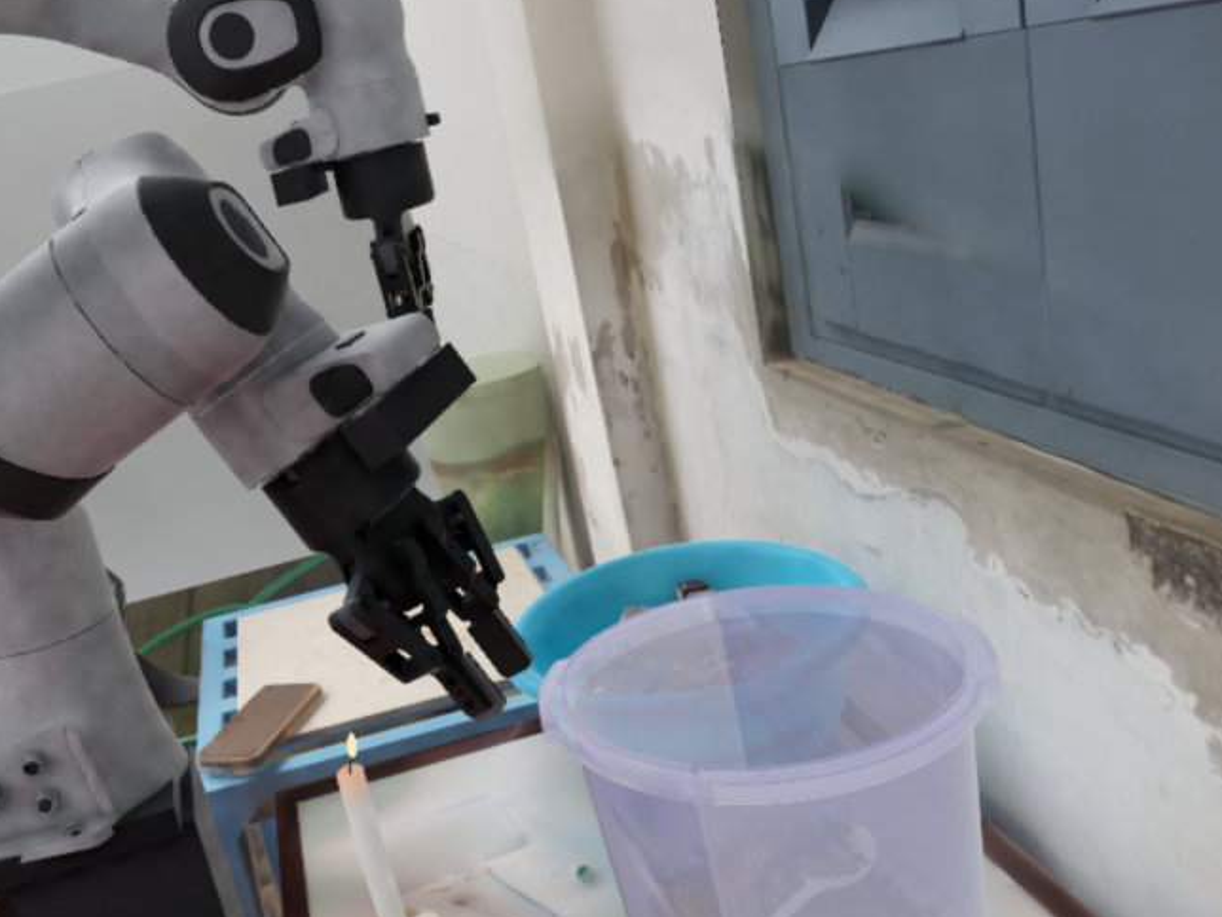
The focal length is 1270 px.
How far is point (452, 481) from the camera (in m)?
1.897
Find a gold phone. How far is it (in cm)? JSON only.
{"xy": [276, 699], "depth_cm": 138.1}
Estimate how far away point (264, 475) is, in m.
0.643
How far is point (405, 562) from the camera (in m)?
0.664
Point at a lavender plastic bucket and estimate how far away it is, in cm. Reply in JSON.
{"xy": [704, 711], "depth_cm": 70.7}
